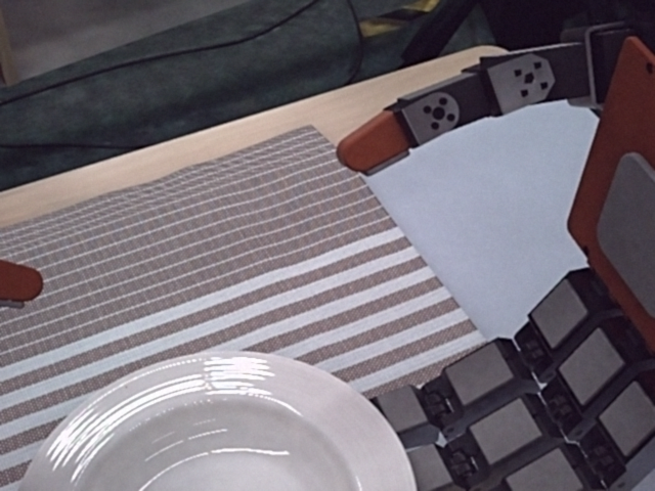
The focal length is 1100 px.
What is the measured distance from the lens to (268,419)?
635 mm

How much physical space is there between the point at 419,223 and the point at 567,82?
32.2cm

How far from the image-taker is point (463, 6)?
1880 mm

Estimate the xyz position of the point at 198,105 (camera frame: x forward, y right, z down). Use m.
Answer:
(1.958, -0.230, -0.249)

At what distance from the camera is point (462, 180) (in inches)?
34.24

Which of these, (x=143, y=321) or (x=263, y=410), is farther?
(x=143, y=321)

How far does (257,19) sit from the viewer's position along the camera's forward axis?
7.018 feet

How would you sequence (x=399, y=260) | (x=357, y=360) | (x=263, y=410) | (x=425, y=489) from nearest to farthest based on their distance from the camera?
(x=425, y=489), (x=263, y=410), (x=357, y=360), (x=399, y=260)

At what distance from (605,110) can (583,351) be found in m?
0.134

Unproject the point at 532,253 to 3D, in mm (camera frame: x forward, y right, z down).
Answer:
(815, 152, 6)

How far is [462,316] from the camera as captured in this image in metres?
0.769

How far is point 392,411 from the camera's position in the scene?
617mm

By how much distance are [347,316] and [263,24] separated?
144.7 cm

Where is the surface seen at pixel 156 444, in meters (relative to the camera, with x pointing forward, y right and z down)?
(0.630, -0.098, 0.114)

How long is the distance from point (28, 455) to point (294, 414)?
0.607ft

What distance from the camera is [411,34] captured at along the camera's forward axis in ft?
6.907

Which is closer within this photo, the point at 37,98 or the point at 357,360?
the point at 357,360

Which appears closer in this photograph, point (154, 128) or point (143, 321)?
point (143, 321)

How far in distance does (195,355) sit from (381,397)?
0.113 m

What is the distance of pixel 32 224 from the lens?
85.4cm

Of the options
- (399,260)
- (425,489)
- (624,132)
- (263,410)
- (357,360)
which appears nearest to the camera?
(624,132)

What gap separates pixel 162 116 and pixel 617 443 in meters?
1.487

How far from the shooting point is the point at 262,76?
6.616 ft
